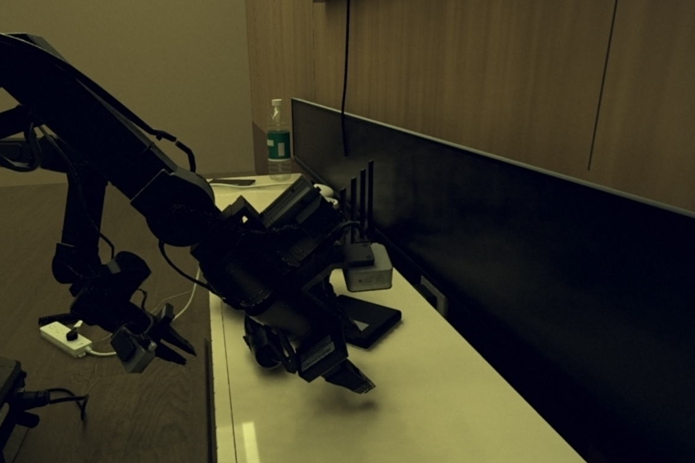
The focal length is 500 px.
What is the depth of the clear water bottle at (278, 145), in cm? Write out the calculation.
True size ≈ 21.9 cm
Endpoints: (277, 105), (280, 180)
Size in pixels = √((280 − 277)² + (180 − 105)²) = 75 px
Distance from the camera = focal length × true size ÷ size in pixels = 500 × 21.9 ÷ 75 = 146.0 cm
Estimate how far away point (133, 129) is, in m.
0.400
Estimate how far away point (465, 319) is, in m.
0.725
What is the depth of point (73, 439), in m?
1.107
